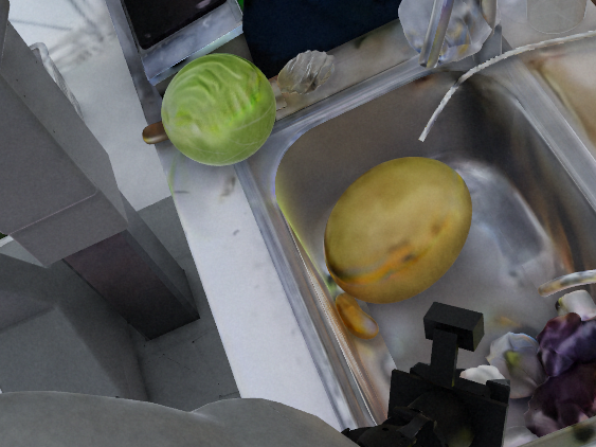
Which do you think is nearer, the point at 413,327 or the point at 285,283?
the point at 285,283

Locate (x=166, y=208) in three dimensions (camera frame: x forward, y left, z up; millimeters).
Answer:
(1732, 290, 33)

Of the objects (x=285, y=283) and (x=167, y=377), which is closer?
(x=285, y=283)

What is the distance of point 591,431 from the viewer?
0.798 meters

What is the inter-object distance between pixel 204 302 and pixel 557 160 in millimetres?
837

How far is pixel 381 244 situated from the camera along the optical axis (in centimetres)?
100.3

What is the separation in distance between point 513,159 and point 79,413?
79.4 cm

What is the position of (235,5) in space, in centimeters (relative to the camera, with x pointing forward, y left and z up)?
(101.3, 8.1, 27.3)

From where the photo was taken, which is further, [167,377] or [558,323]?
[167,377]

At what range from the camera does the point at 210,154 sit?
37.94 inches

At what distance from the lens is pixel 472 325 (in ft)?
2.184

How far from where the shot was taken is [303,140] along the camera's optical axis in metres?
1.054

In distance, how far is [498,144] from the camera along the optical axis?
1112 millimetres

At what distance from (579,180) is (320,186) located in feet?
1.136

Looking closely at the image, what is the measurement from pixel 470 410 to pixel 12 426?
419mm

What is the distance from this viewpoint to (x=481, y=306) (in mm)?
1081

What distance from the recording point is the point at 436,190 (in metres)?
1.020

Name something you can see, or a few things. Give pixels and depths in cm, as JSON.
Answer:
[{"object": "yellow melon", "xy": [430, 219], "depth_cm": 100.6}, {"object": "green cabbage", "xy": [211, 100], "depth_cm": 93.0}, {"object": "purple vegetable scraps", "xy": [559, 333], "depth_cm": 100.4}, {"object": "steel tap", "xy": [433, 43], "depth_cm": 78.7}, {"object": "purple leaf", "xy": [578, 401], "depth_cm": 94.8}]
